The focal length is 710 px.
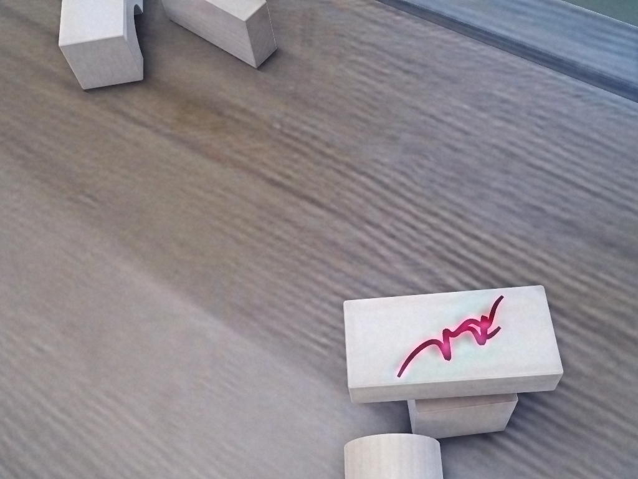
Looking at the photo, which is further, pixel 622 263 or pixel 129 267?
pixel 129 267

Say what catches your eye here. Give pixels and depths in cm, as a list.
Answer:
- flat wooden block (461,358): 20.5 cm
- small wooden block (448,424): 22.6 cm
- wooden arch block (111,33): 31.4 cm

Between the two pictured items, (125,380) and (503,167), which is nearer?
(125,380)

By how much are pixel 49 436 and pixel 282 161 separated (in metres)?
0.14

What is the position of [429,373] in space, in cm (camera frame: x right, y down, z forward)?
(3.2, 3.8, 20.4)

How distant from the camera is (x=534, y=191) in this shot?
28.6 cm

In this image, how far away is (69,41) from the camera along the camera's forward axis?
1.029ft

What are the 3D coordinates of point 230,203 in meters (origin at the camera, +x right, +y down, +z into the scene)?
(-0.037, -0.015, 0.297)

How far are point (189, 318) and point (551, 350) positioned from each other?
0.441ft

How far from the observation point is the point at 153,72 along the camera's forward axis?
34.0cm

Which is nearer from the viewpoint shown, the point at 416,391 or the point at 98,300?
the point at 416,391

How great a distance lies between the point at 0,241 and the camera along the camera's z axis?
11.78 inches

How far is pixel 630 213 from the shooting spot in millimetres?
276

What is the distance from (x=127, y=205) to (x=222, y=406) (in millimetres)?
100

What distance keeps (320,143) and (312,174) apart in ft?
0.06

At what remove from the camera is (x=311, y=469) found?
0.24 metres

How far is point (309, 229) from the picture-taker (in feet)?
0.94

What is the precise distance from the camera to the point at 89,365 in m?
0.27
